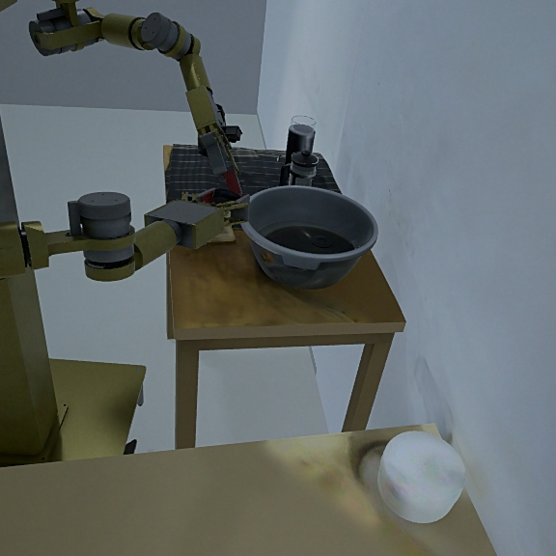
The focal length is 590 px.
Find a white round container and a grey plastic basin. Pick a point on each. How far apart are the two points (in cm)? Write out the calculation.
White round container: at (411, 471), depth ~ 89.8 cm
Grey plastic basin: at (297, 207), depth ~ 145.4 cm
Gap in the image plane ~ 51.7 cm
Depth gap = 145.4 - 89.8 = 55.6 cm
Straight-line distance = sqrt(gap in the image plane**2 + depth gap**2) = sqrt(51.7**2 + 55.6**2) = 75.9 cm
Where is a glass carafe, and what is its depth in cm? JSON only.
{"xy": [297, 174], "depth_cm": 152.2}
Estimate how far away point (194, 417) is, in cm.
136.6
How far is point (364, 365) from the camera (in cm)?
141.4
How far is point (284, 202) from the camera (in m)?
1.44
